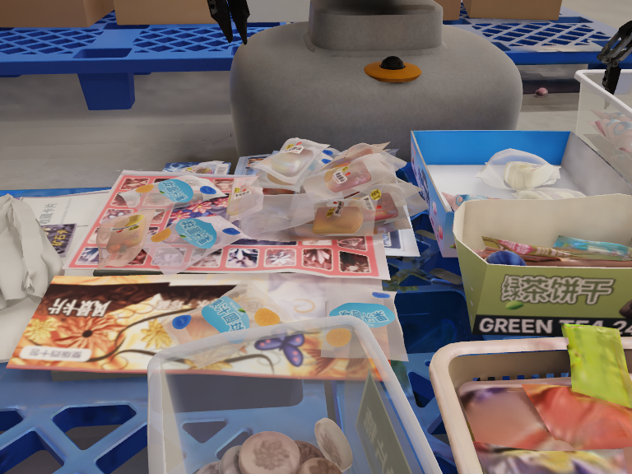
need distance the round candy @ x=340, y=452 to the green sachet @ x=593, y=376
Roughly 0.198 m.

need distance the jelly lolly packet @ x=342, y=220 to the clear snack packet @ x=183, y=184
Roughly 0.232 m.

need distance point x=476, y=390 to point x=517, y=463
Roughly 0.081 m.

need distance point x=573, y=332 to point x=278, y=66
Roughly 0.717 m.

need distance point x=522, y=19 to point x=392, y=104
Roughly 1.225 m.

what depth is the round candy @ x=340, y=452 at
Roughly 0.446 m.

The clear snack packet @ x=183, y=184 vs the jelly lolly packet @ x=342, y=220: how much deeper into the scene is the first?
Roughly 0.103 m.

